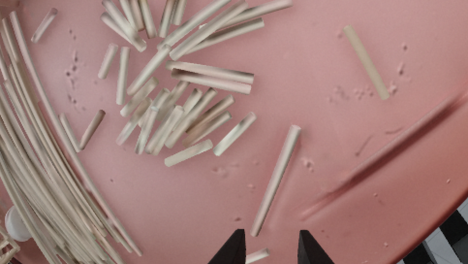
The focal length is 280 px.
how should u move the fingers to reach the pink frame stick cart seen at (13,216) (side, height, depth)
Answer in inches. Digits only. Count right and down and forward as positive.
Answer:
(-8.3, 1.7, 1.3)
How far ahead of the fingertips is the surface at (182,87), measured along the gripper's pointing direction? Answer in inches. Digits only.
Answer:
1.9
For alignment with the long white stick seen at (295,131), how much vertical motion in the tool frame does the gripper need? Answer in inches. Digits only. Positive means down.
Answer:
-1.1
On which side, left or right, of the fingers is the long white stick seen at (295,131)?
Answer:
right
